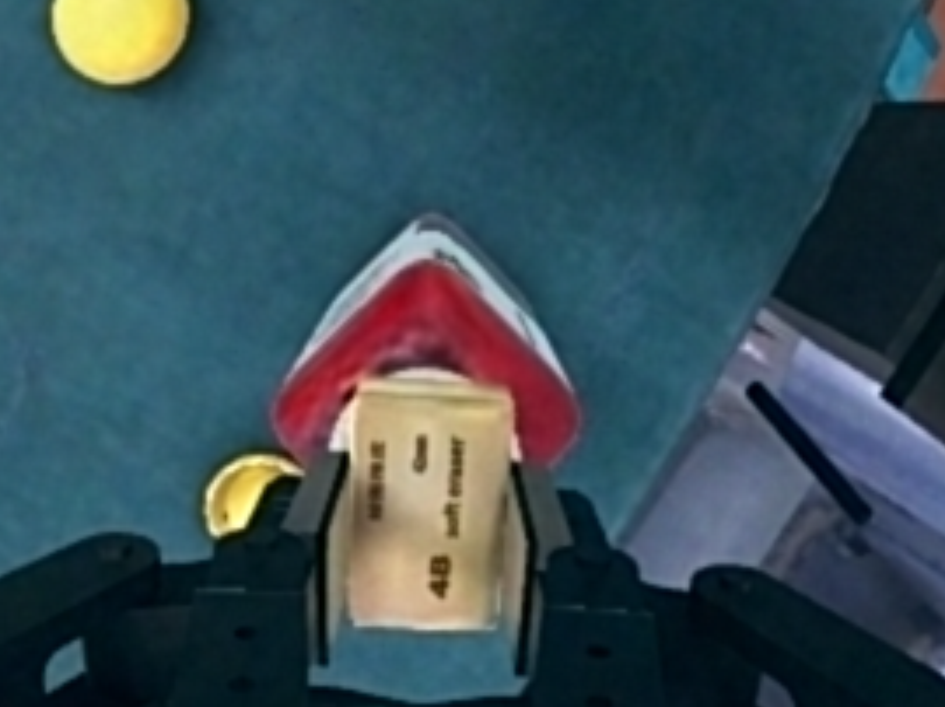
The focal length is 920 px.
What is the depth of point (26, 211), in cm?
34.4
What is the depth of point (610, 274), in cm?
36.0
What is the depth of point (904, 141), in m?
0.462
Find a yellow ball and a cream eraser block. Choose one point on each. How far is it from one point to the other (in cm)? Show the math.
Yellow ball: pixel (127, 40), depth ≈ 29.4 cm
Cream eraser block: pixel (428, 551), depth ≈ 15.2 cm
Offset across the image ≈ 17.2 cm
Depth offset = 29.4 − 15.2 = 14.2 cm
Distance = √(offset across the image² + depth offset²) = √(17.2² + 14.2²) = 22.3 cm
